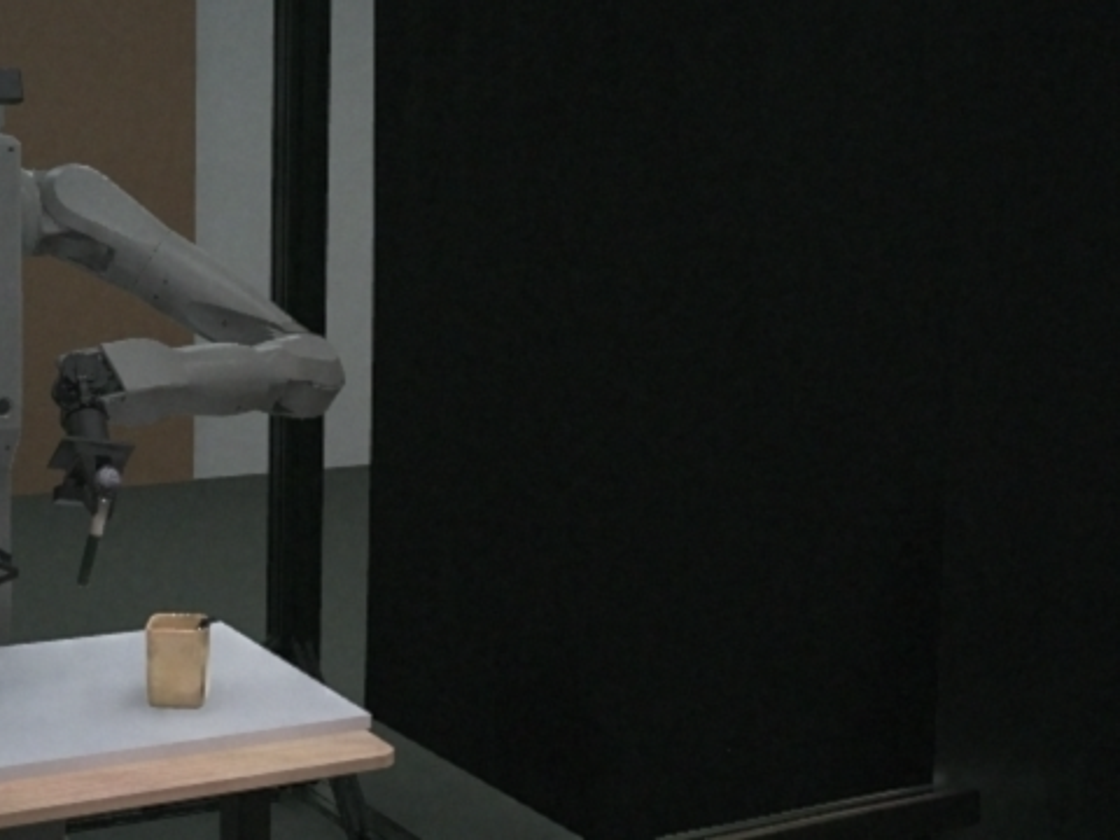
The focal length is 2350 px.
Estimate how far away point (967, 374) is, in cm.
249.9
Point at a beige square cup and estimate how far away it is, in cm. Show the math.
Location: (185, 647)
Edge pixels: (177, 614), (177, 708)
Size in the image = 708 − 614 = 94 px
Actual size ≈ 13.2 cm
Distance from the camera = focal length × actual size ÷ size in the image = 2350 × 13.2 ÷ 94 = 330.0 cm
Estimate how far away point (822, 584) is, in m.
3.786
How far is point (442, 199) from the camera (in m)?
4.834
